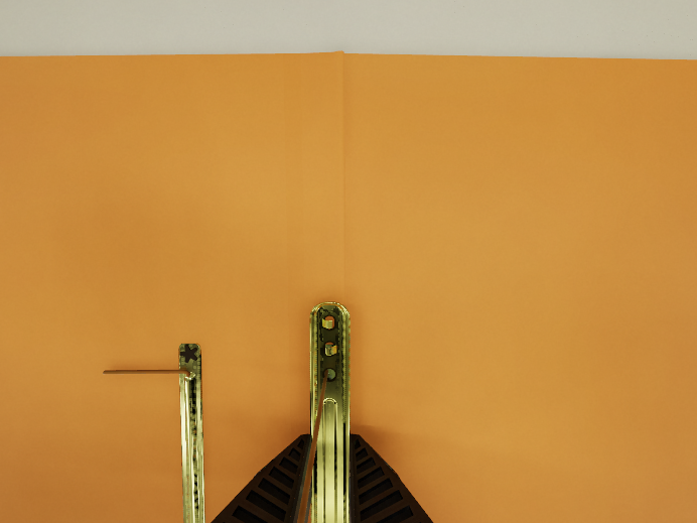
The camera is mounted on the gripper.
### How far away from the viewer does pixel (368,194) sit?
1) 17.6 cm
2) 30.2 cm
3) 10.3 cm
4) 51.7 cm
3

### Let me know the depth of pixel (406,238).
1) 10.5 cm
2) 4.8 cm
1

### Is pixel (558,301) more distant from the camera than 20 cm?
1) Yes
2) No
2

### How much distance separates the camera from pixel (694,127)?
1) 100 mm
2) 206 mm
1

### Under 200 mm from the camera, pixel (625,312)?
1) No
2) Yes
2

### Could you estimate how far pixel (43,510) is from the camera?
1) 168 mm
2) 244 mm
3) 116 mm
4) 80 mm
3

